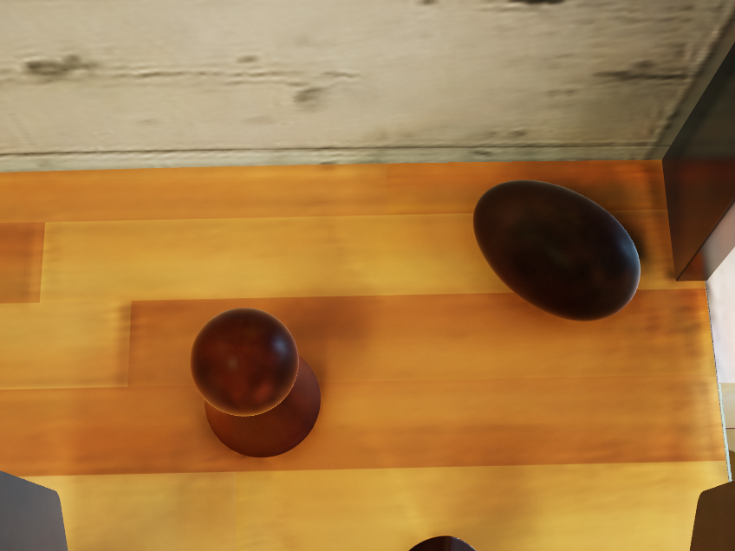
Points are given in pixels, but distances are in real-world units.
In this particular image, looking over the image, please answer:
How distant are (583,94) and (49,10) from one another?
16.2 centimetres

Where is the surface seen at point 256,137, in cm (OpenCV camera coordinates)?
(-3.8, -4.7, 37.0)

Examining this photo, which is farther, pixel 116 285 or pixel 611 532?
pixel 116 285

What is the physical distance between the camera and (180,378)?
36.9 cm

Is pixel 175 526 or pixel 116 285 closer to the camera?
pixel 175 526

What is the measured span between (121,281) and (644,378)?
0.183 meters

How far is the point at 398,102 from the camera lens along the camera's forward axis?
0.347 m

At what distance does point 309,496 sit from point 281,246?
0.288 feet

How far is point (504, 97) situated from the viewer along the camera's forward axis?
0.345m

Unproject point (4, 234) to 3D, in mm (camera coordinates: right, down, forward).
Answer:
(-128, -14, 385)

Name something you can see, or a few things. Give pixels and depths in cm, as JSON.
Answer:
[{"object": "dark brown egg", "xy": [566, 247], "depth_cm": 34.1}, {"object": "reddish-brown game pawn", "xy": [247, 362], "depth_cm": 29.5}]

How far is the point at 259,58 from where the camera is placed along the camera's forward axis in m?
0.319

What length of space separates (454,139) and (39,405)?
0.167 m

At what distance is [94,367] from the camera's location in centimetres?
37.0

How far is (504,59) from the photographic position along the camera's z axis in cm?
32.2

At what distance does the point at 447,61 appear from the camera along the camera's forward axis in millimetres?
323

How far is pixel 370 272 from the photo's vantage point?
38.0 cm
